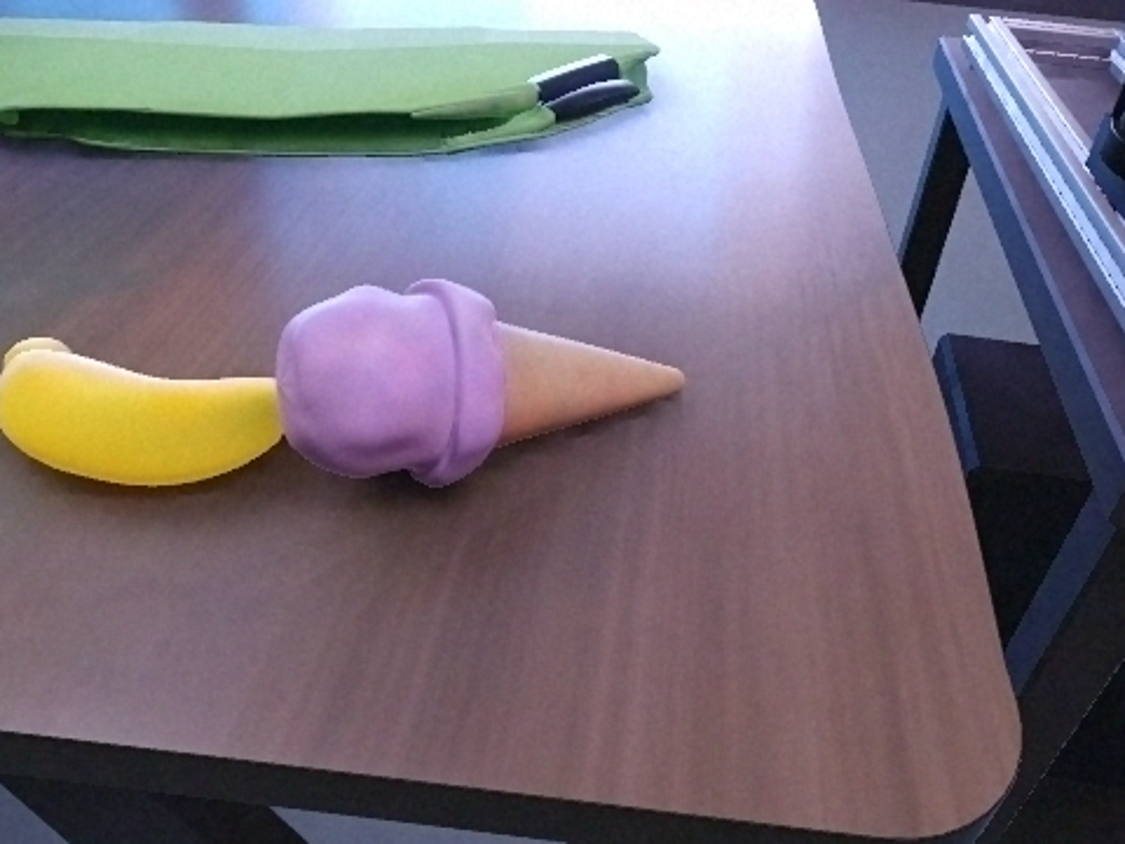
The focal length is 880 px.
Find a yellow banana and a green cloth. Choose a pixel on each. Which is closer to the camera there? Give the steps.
Yellow banana: at (52, 418), depth ≈ 16.6 cm
Green cloth: at (36, 66), depth ≈ 30.9 cm
Comparison: 16.6 < 30.9
Closer: yellow banana
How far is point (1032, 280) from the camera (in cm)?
36.7
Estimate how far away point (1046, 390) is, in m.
0.64
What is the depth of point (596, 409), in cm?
19.1
